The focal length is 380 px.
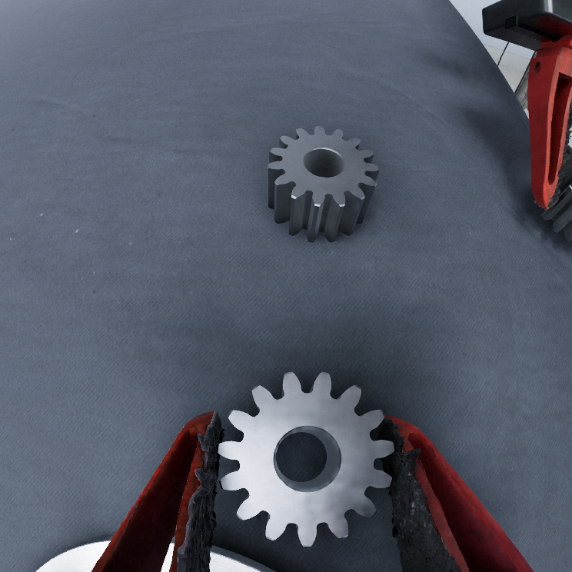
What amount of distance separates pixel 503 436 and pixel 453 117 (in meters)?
0.174

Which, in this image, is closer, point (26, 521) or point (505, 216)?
point (26, 521)

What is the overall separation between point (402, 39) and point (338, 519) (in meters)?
0.294

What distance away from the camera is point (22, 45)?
239mm

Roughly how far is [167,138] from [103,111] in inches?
2.17

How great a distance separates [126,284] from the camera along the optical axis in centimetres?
14.0

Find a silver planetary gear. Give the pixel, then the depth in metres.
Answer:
[340,439], 0.081 metres

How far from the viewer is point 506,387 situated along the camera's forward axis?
12.7 centimetres

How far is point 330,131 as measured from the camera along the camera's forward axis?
0.179 m

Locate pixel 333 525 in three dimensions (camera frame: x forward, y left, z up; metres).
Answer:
(0.072, -0.011, -0.054)

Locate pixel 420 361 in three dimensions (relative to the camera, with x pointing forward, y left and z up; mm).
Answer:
(131, -50, -28)

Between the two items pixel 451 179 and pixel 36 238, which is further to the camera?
pixel 451 179

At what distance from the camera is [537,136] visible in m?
0.126

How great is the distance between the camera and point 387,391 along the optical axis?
4.97 inches

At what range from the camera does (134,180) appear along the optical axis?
0.163 metres

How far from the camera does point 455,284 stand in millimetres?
145

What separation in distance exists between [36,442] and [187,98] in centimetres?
18.6

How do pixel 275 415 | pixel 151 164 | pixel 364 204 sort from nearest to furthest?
1. pixel 275 415
2. pixel 364 204
3. pixel 151 164
